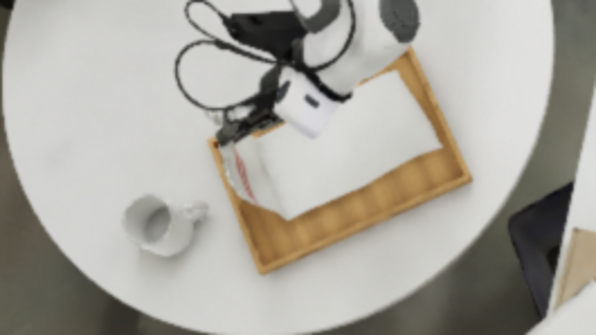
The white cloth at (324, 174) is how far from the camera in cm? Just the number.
190
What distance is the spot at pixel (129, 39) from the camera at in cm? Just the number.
206
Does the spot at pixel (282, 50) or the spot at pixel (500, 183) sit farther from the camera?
spot at pixel (500, 183)
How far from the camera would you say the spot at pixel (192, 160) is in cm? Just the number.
199
